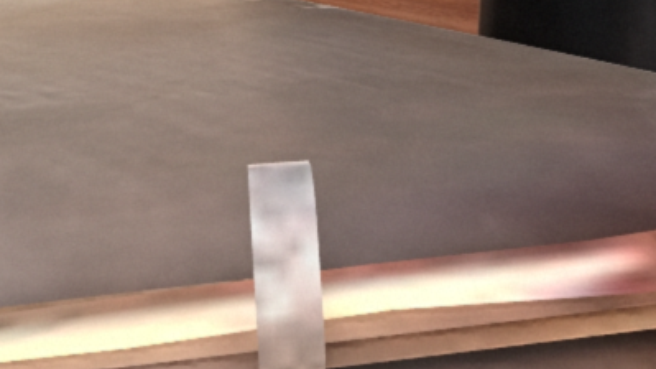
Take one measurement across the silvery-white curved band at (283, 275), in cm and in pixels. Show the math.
Actual span ≈ 1.3 cm
Opposite edges: (253, 277), (320, 273)
Span in the image = √((320 − 253)² + (277 − 273)²) = 67 px
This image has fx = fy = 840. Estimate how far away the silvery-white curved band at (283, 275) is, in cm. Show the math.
Depth = focal length × actual span ÷ span in the image = 840 × 1.3 ÷ 67 = 16.3 cm
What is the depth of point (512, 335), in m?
0.17
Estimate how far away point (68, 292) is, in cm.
20.2
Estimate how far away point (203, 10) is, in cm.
44.2
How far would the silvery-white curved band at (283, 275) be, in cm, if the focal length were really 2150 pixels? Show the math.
Depth = focal length × actual span ÷ span in the image = 2150 × 1.3 ÷ 67 = 41.7 cm
